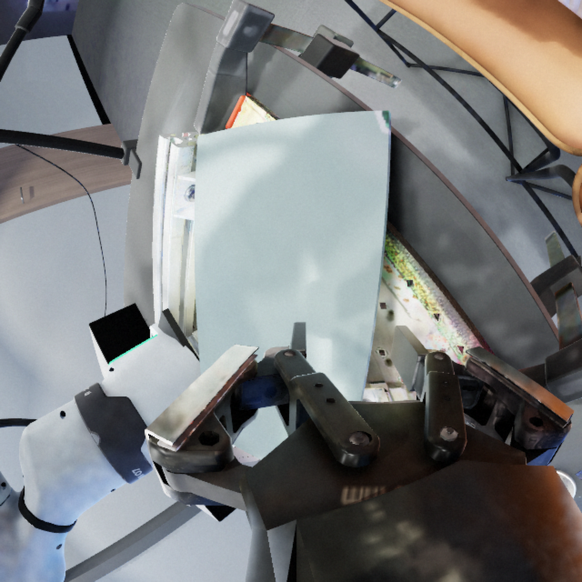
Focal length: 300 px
the tan chair at (570, 174) camera distance	149 millimeters
the spot at (175, 288) camera range	312 millimeters
line length the tan chair at (570, 174) to the spot at (338, 306)	219 millimeters
the spot at (55, 515) depth	164 millimeters
depth gap the spot at (338, 306) vs the spot at (500, 480)	146 millimeters
